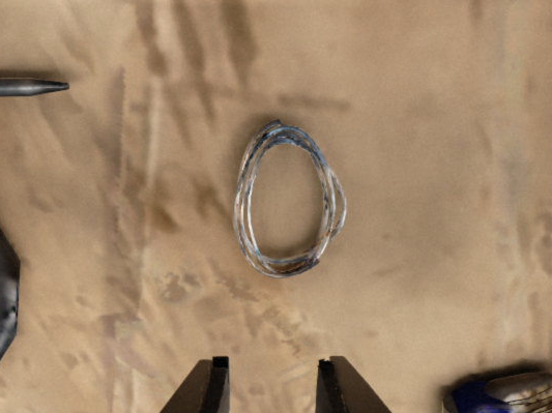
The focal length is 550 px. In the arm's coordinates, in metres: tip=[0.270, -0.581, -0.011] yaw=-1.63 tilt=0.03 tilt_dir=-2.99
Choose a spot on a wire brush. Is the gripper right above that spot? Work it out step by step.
Wire brush: pixel (504, 393)
Going straight down, the gripper lands at: (269, 213)
Offset right in the picture ≈ 0.074 m
Offset up in the picture ≈ -0.060 m
Picture right, in the arm's axes = (cos(yaw), sin(yaw)) = (cos(-1.63), sin(-1.63)) = (-0.059, -0.998)
Picture up, in the arm's axes = (-sin(yaw), cos(yaw)) = (0.998, -0.059)
Move = offset right × picture right + offset up × picture up = 0.074 × (-0.059, -0.998) + (-0.060) × (0.998, -0.059) = (-0.064, -0.070) m
Goal = tip + move = (0.270, -0.581) + (-0.064, -0.070) = (0.206, -0.651) m
Length of the move = √((-0.064)² + (-0.070)²) = 0.095 m
Lined up (within 0.02 m)? 0.095 ≥ 0.02, so no
